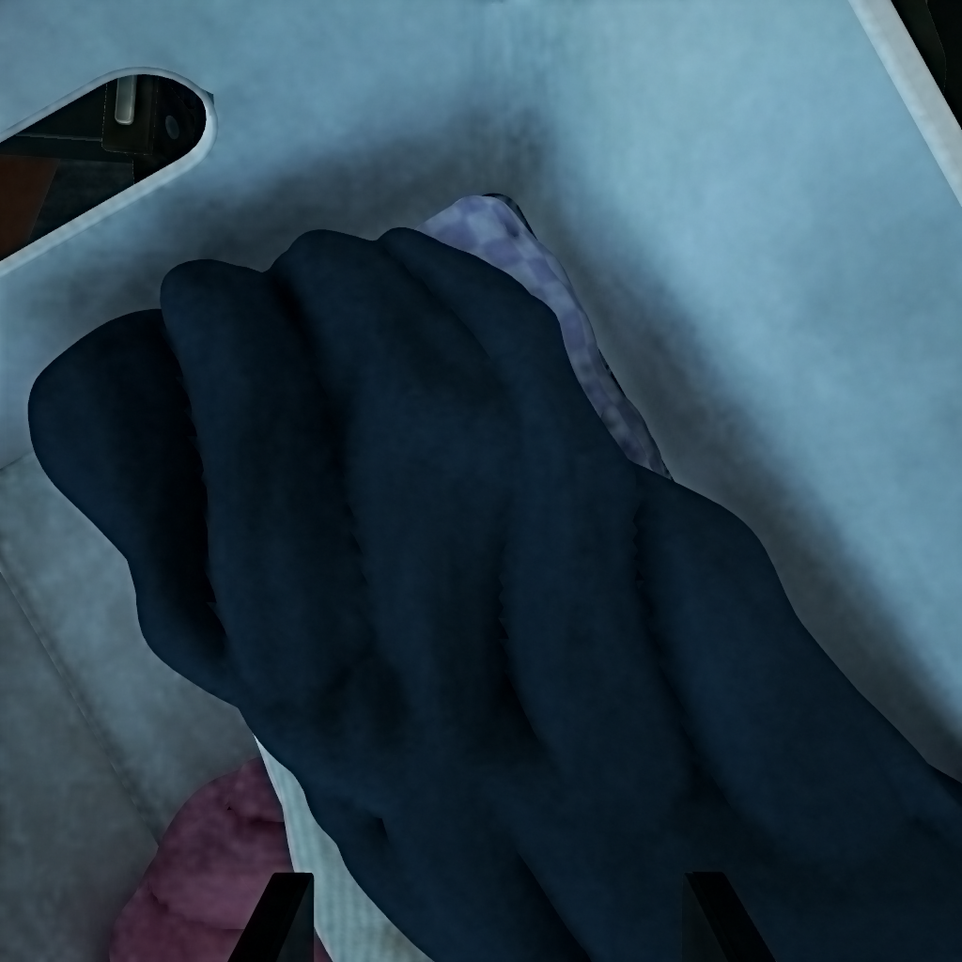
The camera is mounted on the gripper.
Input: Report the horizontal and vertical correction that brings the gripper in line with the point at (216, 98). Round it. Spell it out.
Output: left six centimetres, up seventeen centimetres
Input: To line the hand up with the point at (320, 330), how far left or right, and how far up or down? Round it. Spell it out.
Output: left five centimetres, up twelve centimetres
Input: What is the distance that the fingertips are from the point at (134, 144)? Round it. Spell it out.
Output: twenty-three centimetres
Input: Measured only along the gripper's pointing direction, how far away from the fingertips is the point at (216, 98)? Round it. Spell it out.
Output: three centimetres
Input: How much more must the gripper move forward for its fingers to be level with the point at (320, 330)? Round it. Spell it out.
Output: five centimetres
